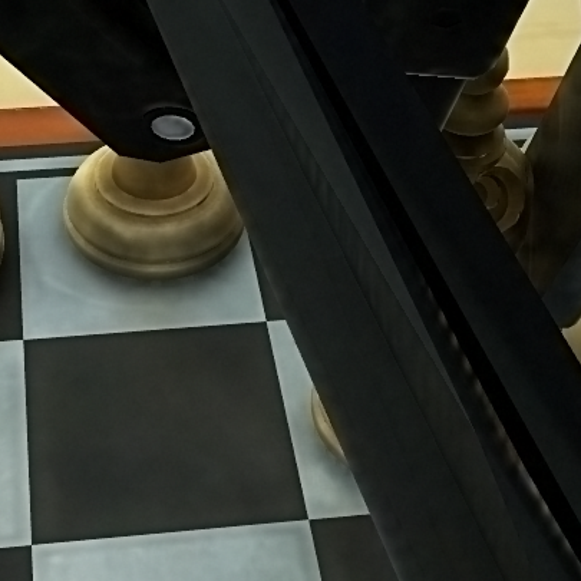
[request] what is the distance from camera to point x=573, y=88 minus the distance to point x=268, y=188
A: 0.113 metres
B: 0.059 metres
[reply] A
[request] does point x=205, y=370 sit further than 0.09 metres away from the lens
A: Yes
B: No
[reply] A
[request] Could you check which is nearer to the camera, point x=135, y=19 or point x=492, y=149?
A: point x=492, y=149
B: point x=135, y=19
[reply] B
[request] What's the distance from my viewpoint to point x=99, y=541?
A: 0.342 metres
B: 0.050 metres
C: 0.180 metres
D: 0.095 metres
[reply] C
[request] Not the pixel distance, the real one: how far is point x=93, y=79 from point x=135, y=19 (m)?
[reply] 0.007 metres
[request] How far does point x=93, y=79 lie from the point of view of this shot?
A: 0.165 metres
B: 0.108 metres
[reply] B
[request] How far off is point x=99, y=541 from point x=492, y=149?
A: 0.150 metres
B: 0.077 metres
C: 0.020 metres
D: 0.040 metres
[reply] B
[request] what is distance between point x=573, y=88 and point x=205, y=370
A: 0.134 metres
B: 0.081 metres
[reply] B
